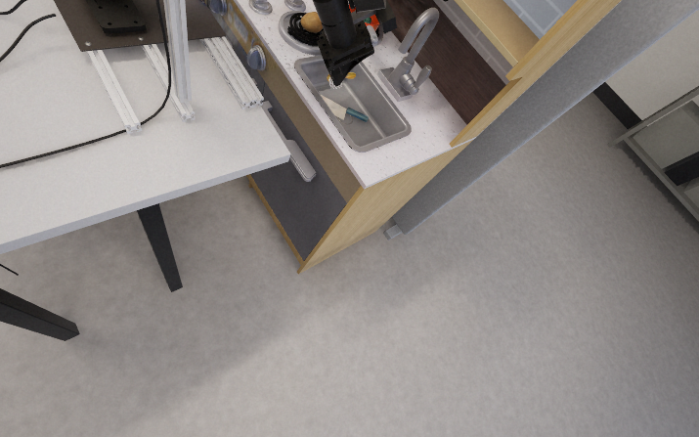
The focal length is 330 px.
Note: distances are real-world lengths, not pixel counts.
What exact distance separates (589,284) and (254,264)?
1.65m

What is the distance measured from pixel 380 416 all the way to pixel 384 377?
0.12 m

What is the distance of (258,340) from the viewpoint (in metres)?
1.00

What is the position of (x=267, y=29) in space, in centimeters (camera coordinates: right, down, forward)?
(-18.6, -42.6, 73.9)

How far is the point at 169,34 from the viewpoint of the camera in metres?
0.45

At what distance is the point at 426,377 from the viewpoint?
114.9cm

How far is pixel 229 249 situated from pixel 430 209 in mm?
719

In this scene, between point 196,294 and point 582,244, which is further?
point 582,244

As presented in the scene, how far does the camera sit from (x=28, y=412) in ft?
2.46

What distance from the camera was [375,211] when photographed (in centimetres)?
94.9

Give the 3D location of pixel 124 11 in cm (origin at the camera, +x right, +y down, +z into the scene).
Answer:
(-39.4, -36.3, 56.6)

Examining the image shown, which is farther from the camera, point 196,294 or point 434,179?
point 434,179

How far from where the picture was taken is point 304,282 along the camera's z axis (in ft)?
3.74

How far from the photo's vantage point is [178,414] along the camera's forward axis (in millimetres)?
852

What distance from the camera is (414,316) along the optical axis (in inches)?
48.74

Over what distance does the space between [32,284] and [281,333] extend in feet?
2.27

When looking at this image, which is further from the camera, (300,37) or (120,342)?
(120,342)
